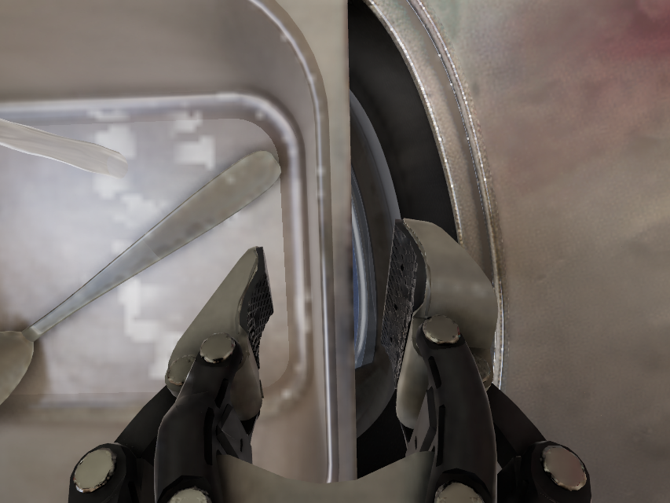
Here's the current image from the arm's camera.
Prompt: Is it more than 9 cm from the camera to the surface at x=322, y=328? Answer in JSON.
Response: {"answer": true}

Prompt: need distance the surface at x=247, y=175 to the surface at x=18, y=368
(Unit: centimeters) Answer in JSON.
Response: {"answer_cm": 21}

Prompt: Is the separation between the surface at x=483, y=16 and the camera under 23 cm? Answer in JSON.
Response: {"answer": true}

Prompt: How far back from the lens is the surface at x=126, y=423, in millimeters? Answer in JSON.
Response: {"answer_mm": 242}

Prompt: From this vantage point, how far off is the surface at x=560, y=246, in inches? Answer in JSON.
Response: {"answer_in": 5}

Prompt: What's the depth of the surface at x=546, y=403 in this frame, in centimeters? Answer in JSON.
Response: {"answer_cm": 15}

